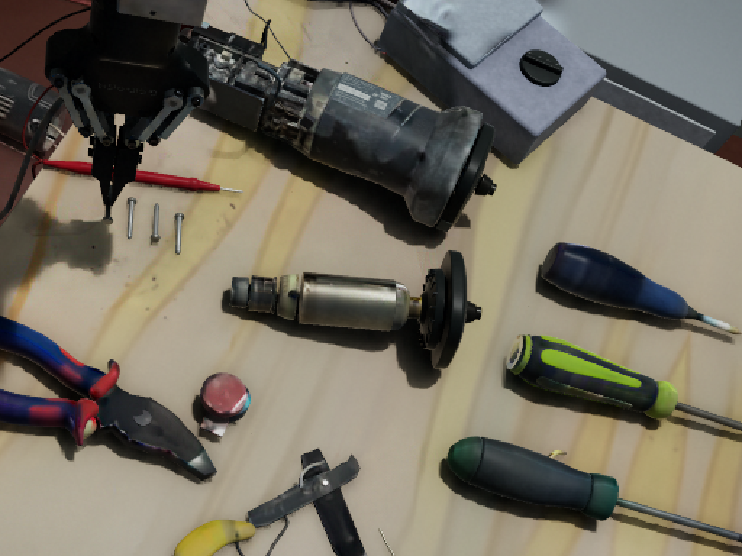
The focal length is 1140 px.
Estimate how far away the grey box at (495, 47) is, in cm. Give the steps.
Physical span ≈ 11.3 cm
Endpoints: (446, 105), (536, 1)
Span in pixels = √((536 − 446)² + (105 − 1)²) = 138 px
Depth = focal length × physical span ÷ span in pixels = 1140 × 11.3 ÷ 138 = 93.3 cm
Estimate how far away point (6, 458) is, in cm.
69.1
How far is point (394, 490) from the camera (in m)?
0.744
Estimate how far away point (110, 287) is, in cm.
75.8
